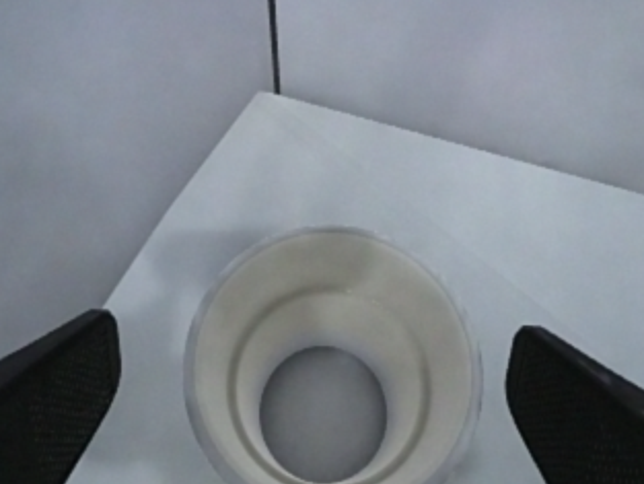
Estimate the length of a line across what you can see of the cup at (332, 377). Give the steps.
Physical size ≈ 7.1 cm
Endpoints: (183, 377), (483, 377)
Size in the image = 483 - 183 = 300 px
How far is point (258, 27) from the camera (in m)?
0.261
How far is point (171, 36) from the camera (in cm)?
19.1
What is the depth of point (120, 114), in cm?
17.8
